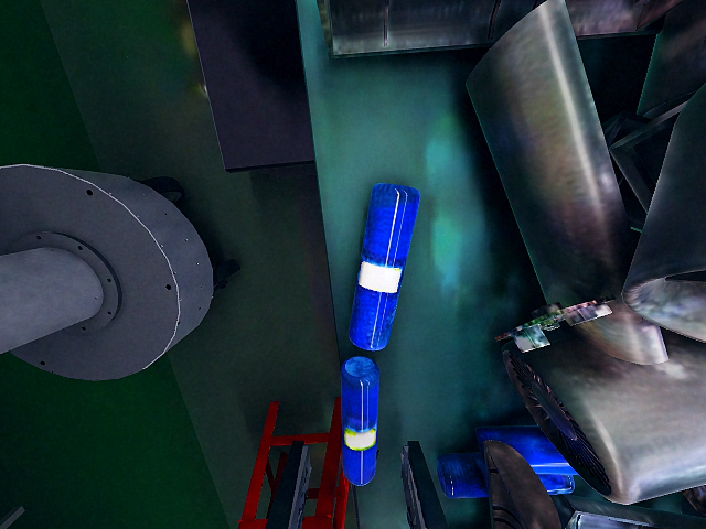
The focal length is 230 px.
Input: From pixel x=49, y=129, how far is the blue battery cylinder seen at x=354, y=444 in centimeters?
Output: 130.2
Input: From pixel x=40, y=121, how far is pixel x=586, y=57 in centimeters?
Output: 134.5
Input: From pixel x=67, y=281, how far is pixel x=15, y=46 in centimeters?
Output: 84.1
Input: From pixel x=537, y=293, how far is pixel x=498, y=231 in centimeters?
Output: 3.6
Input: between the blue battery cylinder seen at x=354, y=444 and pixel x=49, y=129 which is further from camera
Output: pixel x=49, y=129
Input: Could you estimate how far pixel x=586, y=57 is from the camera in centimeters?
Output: 7.9
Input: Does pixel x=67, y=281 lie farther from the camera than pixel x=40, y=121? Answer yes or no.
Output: no
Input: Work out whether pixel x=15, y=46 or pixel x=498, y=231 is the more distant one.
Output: pixel x=15, y=46
